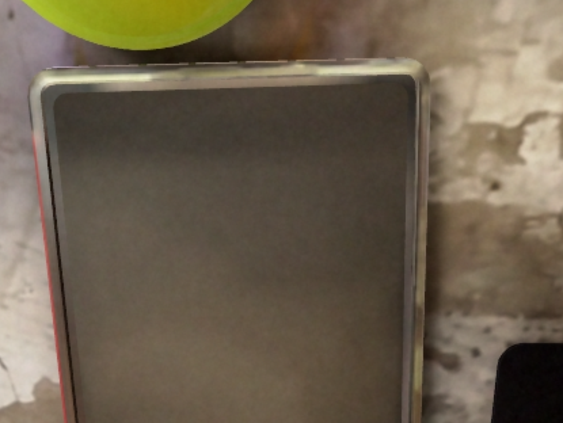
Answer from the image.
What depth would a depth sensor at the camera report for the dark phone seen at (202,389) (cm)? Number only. 9.0
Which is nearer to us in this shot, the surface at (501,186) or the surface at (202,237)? surface at (202,237)
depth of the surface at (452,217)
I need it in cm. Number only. 10.8
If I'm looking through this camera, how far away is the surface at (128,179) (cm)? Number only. 8.4
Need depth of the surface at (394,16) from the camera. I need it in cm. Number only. 10.2
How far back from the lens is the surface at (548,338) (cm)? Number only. 11.3
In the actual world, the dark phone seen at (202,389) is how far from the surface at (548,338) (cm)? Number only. 9.1
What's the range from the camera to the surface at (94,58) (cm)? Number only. 9.7
